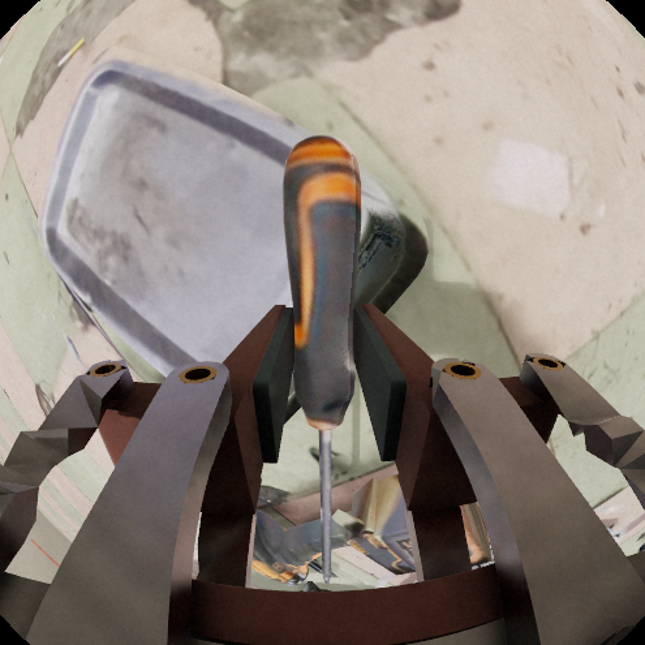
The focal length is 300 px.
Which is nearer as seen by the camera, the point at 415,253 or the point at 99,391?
the point at 99,391

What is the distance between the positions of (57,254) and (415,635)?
357 millimetres

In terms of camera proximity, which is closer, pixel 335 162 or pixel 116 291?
pixel 335 162

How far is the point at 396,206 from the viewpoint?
0.487 ft

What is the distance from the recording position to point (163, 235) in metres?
0.198

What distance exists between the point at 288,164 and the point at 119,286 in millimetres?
216

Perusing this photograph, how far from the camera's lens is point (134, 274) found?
0.215 meters

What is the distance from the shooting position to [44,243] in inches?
8.16

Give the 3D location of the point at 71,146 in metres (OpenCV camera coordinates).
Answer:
(-0.235, -0.166, 0.173)

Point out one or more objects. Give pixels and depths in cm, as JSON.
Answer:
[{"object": "screwdriver", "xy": [330, 173], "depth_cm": 8.6}]

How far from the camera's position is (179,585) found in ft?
0.041

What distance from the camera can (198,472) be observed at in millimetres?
24

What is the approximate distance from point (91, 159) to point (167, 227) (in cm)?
12.0

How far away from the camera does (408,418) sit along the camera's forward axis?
49 mm

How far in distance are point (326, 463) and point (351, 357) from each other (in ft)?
0.161

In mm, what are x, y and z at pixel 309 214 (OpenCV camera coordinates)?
(-4, -34, 89)

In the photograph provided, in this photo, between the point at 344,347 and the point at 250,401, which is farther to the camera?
the point at 344,347

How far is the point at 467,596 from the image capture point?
0.014 meters
